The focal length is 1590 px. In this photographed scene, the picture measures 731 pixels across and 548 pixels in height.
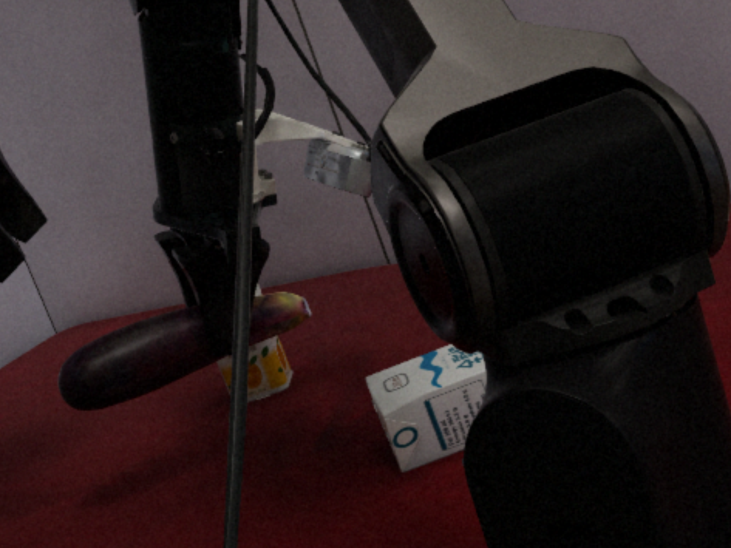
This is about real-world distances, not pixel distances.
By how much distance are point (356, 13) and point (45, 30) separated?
96.0 centimetres

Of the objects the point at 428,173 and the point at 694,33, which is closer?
the point at 428,173

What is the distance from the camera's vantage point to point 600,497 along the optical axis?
469 mm

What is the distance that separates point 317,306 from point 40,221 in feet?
1.124

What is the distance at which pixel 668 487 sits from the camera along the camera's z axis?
47.2 centimetres

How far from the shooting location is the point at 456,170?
1.575 ft

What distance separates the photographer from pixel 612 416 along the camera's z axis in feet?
1.509

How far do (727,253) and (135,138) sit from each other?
0.622m

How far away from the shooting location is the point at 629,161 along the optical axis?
482mm

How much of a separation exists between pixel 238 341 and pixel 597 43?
207mm

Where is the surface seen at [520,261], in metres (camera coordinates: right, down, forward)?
(0.046, -0.004, 0.472)

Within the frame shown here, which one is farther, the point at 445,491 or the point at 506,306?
the point at 445,491

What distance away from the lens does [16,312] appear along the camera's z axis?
1576 mm

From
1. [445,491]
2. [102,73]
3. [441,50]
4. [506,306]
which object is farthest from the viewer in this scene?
[102,73]

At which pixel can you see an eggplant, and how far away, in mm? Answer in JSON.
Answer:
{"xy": [104, 360], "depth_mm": 947}

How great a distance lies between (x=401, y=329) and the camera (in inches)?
45.60

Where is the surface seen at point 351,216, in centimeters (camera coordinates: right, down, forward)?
(-1.2, -5.0, 137.9)

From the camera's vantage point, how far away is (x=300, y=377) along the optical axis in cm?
113.3
